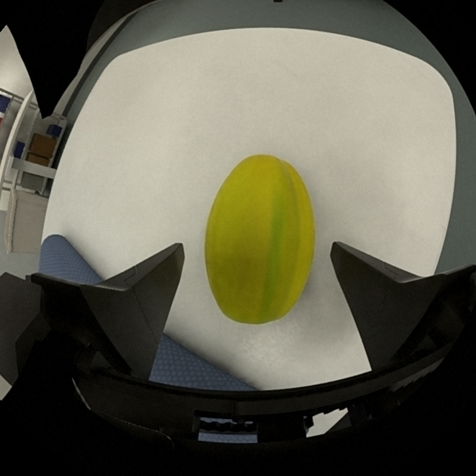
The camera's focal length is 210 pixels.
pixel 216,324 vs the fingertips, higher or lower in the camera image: lower
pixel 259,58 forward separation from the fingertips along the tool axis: 13cm
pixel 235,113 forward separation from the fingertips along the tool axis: 10cm
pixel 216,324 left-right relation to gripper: left
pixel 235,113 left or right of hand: left
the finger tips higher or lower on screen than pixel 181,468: higher
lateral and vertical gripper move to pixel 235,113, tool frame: left: 2cm, up: 8cm
